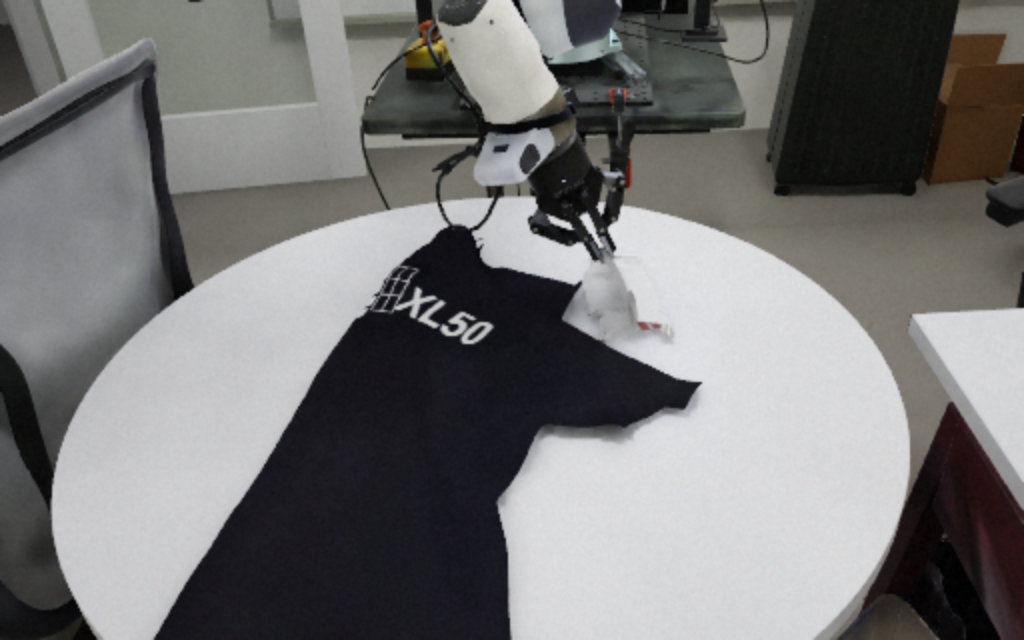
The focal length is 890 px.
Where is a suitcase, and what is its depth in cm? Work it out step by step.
Position in the image: (847, 55)
Opposite edges: (780, 79), (935, 112)
Size in the image = √((935 − 780)² + (112 − 79)²) = 158 px
True size ≈ 49.4 cm
Depth = focal length × true size / size in the image = 890 × 49.4 / 158 = 278.3 cm
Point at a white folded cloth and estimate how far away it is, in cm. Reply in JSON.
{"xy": [607, 291], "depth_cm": 113.0}
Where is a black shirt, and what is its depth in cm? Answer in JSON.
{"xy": [411, 451], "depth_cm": 89.6}
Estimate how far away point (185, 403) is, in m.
1.00
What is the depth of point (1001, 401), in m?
0.93
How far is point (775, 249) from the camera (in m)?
2.67
